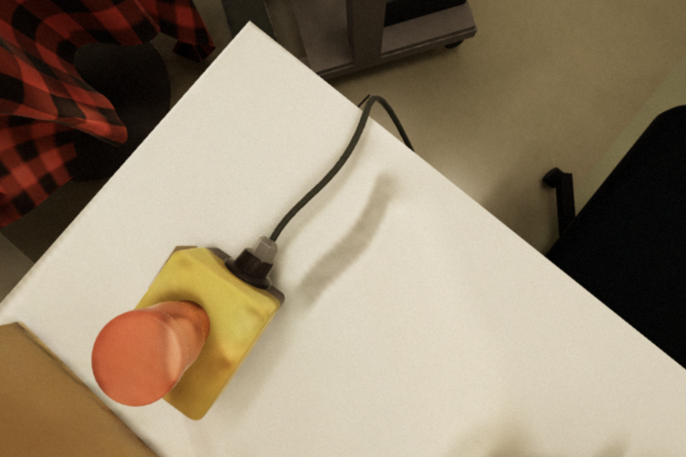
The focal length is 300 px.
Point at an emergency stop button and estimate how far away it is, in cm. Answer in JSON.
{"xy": [174, 352], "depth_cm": 12.8}
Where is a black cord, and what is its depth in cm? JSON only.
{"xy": [380, 100], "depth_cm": 22.9}
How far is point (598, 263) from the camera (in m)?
0.497
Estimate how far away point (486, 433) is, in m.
0.220
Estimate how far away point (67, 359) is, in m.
0.228
